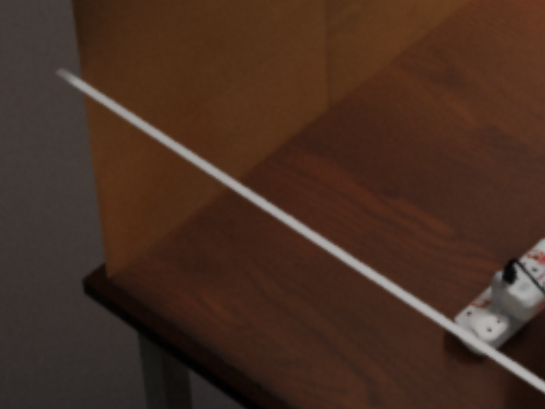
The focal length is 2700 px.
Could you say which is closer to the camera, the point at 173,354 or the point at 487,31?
the point at 173,354

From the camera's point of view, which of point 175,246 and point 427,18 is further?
point 427,18

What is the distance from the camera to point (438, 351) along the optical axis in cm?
329.8

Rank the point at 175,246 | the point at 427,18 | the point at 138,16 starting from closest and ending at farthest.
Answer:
the point at 138,16 → the point at 175,246 → the point at 427,18

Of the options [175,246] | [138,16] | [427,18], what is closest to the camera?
[138,16]

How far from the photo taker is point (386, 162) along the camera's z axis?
353.2cm

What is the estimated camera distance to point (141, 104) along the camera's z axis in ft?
10.724

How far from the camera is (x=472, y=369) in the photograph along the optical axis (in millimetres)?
3275

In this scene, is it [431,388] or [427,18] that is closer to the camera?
[431,388]

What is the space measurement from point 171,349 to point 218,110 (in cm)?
31.1

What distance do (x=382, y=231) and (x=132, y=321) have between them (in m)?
0.342

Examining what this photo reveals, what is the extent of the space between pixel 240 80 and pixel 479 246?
0.368m

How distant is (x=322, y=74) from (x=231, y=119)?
174mm

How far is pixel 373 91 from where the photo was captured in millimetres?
3628

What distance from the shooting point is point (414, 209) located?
11.381ft

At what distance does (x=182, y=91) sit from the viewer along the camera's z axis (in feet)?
10.897

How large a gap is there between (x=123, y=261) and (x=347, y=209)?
298mm

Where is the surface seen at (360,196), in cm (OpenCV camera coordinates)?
(11.4, -1.0, 349.0)

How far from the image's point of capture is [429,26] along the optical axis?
12.145ft

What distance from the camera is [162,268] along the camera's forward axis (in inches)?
134.56

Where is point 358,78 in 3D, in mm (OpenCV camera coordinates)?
(116, -169, 3626)

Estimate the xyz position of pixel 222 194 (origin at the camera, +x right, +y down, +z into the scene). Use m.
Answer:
(-0.064, -0.013, 3.504)

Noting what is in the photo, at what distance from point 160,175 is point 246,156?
0.559ft
